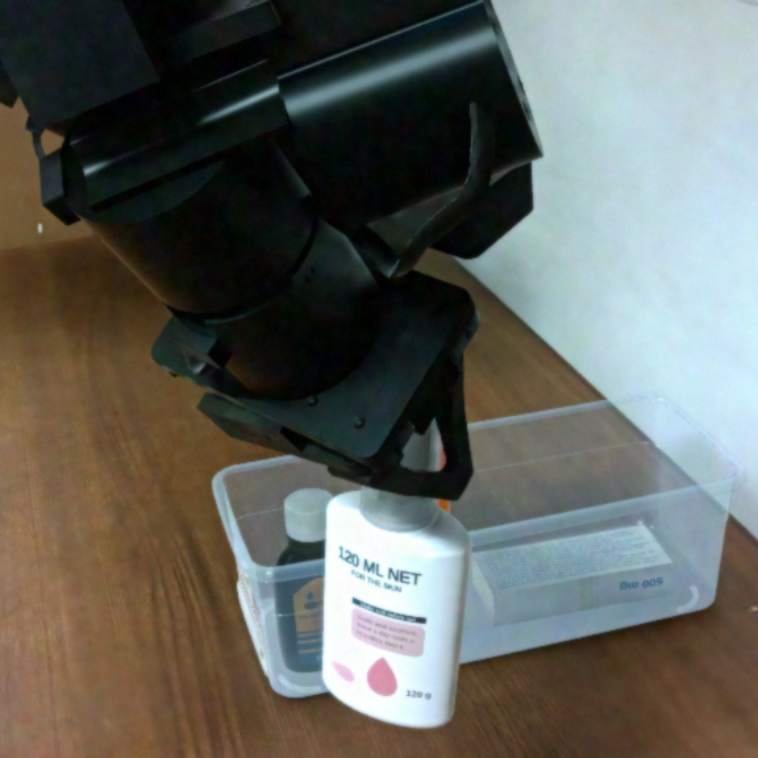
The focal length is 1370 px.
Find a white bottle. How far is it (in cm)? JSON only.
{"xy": [398, 650], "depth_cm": 56.2}
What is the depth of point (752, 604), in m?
0.885
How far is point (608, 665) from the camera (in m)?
0.837
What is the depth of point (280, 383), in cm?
43.7
